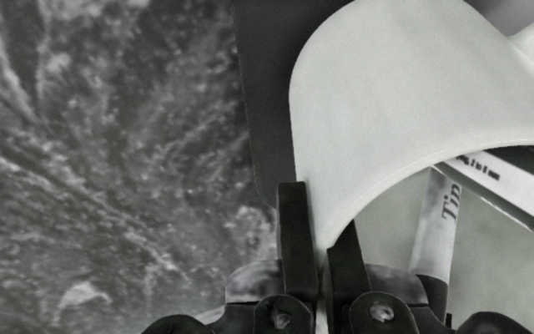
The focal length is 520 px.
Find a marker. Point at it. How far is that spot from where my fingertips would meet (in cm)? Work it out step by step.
Where the fingertips would meet: pixel (312, 211), depth ≈ 14.0 cm
Marker: pixel (441, 233), depth ≈ 14.4 cm
Forward = object depth − fingertip depth = 14.4 − 14.0 = 0.4 cm
Right of the fingertips ≈ 3.6 cm
Down from the fingertips ≈ 0.6 cm
Distance = √(forward² + right² + down²) = √(0.4² + 3.6² + 0.6²) = 3.7 cm
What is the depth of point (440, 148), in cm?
10.0
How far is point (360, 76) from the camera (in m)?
0.137
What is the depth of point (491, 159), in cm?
11.0
